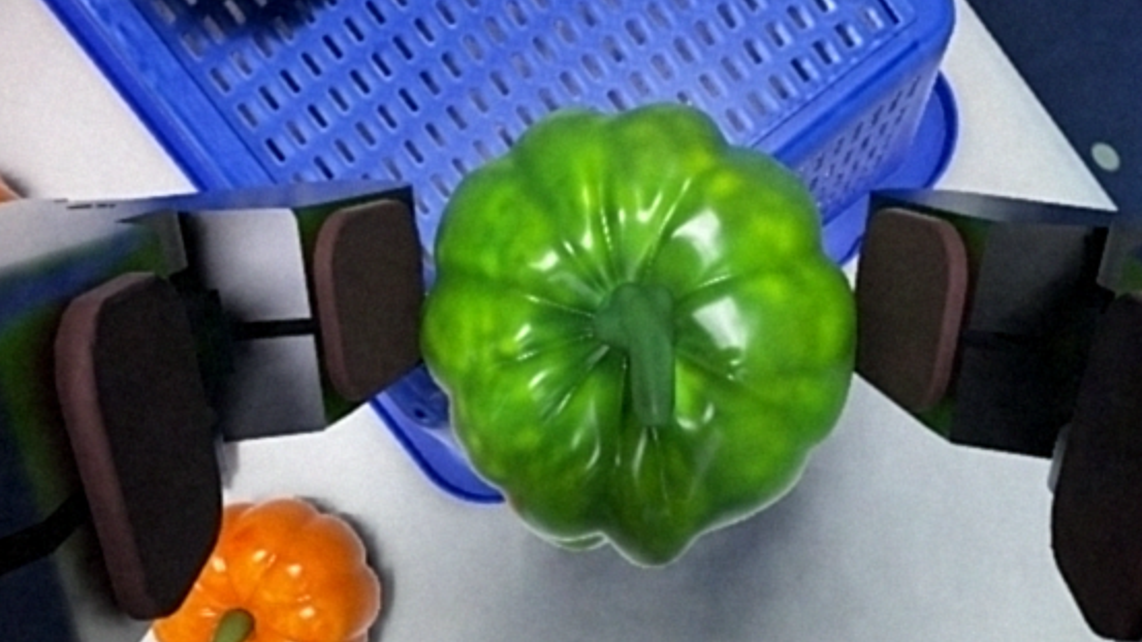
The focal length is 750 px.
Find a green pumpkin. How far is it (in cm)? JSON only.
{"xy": [709, 358], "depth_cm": 12.1}
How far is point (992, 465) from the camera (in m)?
0.32
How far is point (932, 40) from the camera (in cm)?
20.6
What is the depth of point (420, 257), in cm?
13.5
